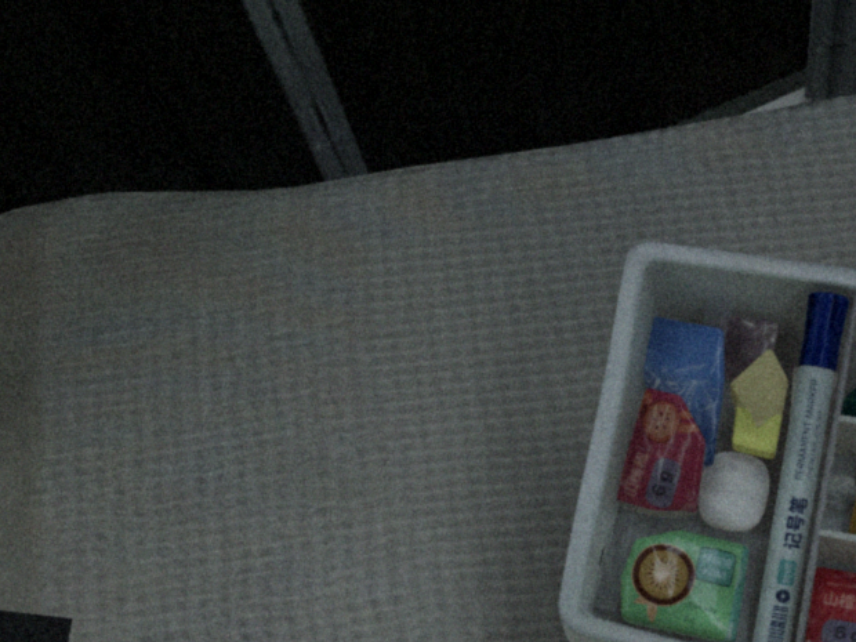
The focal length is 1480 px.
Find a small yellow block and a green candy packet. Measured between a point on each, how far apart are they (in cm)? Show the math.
Small yellow block: at (758, 403), depth: about 58.3 cm
Green candy packet: at (692, 597), depth: about 56.6 cm
Offset across the image: about 7.9 cm
Depth offset = 58.3 - 56.6 = 1.7 cm
Straight-line distance = sqrt(offset across the image^2 + depth offset^2) = sqrt(7.9^2 + 1.7^2) = 8.1 cm
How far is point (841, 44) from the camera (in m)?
1.55
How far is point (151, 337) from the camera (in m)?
0.87
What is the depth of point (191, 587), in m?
0.81
